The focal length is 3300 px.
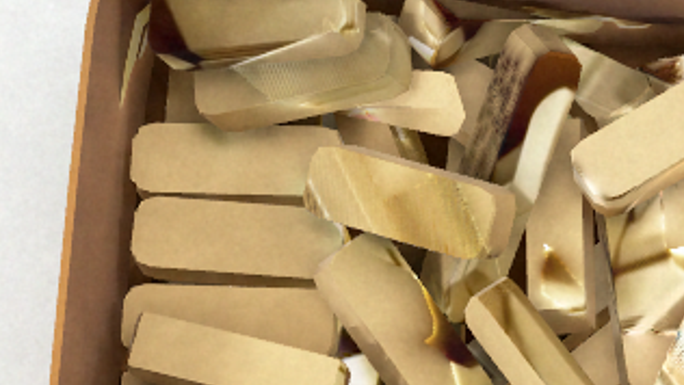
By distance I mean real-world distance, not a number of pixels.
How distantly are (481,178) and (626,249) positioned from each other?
86 mm

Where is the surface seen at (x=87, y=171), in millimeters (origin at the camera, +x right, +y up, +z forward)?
(-131, 11, 1706)

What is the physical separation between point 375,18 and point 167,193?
15.3 centimetres

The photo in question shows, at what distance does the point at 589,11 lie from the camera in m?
1.790

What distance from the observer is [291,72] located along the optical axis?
1759 millimetres

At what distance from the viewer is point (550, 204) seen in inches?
69.09

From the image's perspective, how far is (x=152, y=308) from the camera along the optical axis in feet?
5.832

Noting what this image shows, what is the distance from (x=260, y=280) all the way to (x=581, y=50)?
0.709 feet

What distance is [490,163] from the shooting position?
5.721 feet

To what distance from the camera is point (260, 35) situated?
1.739 metres

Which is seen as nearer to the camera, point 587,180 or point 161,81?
point 587,180

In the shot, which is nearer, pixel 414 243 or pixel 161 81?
pixel 414 243

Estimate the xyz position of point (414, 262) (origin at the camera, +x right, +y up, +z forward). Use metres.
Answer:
(0.040, -0.038, 1.800)

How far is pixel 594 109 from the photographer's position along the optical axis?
5.822ft

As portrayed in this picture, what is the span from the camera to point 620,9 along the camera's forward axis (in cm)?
178.0

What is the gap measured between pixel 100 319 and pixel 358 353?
141mm
